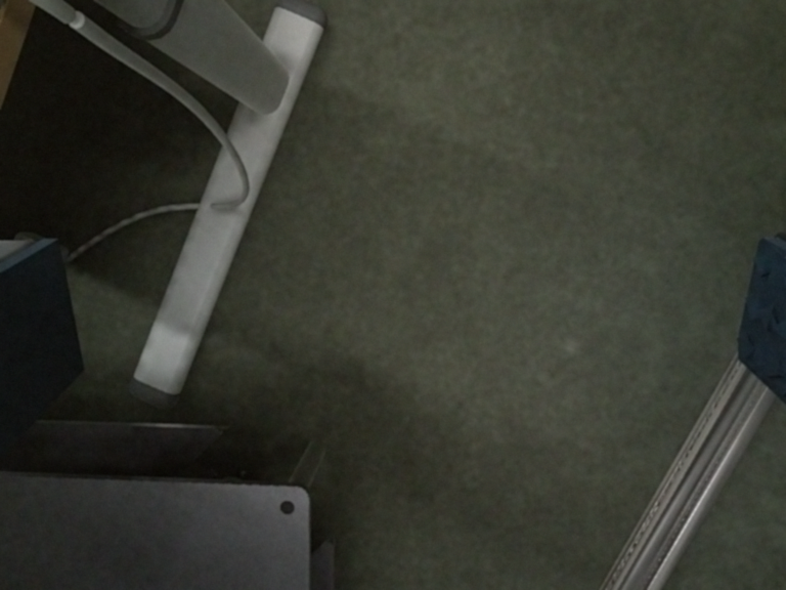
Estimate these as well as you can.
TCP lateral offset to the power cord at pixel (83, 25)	13.4 cm left.
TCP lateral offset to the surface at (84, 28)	13.4 cm left.
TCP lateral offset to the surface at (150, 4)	16.2 cm left.
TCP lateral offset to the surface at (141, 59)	13.4 cm left.
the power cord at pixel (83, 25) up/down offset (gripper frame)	4.0 cm up.
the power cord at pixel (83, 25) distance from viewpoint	28.1 cm.
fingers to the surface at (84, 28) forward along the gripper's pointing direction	21.7 cm.
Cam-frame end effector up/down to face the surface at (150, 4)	Up.
